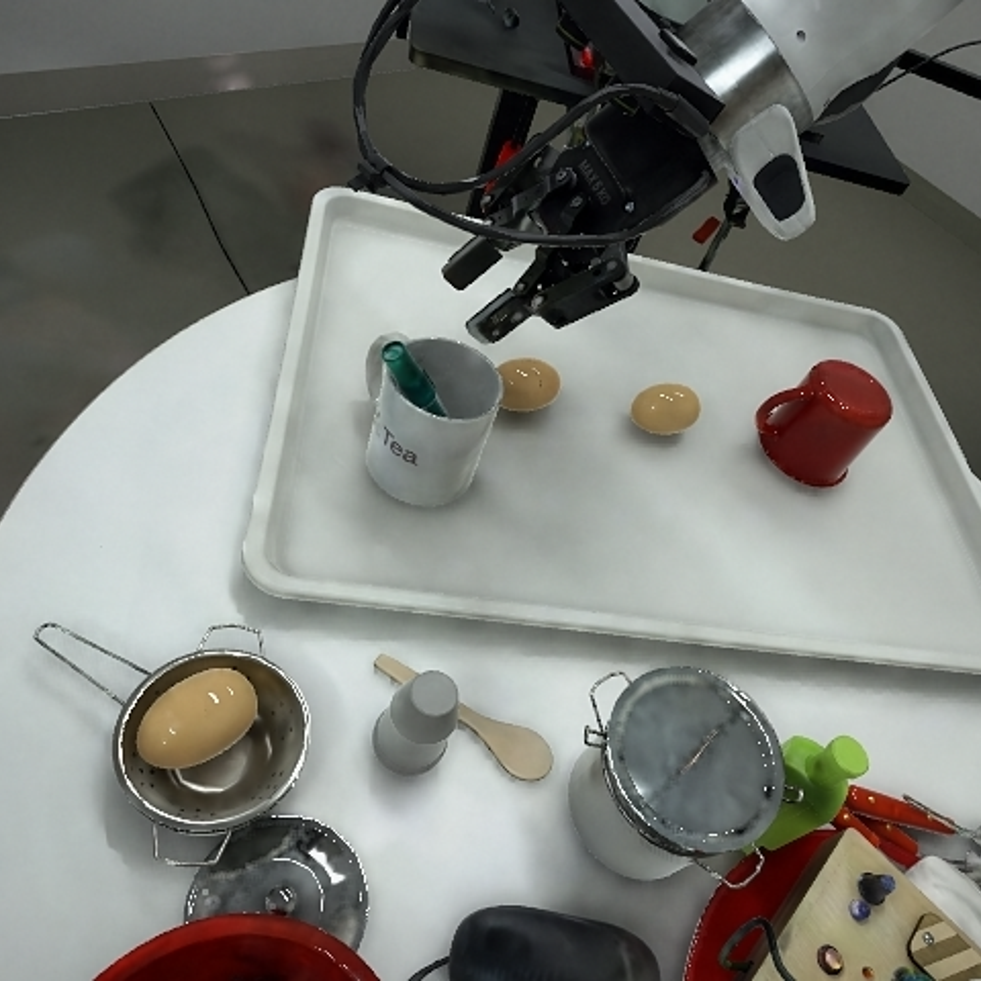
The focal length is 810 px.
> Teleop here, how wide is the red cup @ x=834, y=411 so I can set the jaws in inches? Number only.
4.4
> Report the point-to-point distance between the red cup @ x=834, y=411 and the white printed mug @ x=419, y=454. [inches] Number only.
14.2
